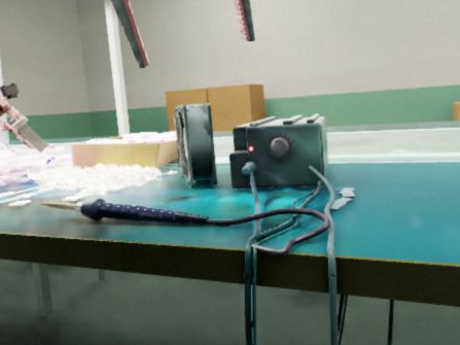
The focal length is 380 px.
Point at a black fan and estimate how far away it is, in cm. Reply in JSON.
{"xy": [187, 132], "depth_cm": 53.8}
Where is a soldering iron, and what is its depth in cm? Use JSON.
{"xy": [89, 210], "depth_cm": 40.7}
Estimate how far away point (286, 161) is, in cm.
50.5
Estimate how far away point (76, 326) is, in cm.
155.5
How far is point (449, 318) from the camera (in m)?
1.433
